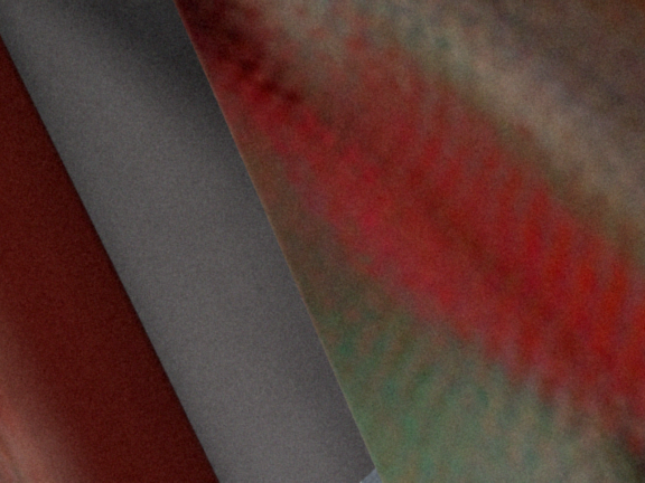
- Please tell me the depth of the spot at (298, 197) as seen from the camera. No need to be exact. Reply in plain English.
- The depth is 52cm.
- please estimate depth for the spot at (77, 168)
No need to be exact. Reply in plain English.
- 61cm or so.
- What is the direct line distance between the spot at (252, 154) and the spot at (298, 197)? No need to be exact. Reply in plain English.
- Just about 1cm.
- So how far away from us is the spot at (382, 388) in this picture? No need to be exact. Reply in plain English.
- 54cm or so.
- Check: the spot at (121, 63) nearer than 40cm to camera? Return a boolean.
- False
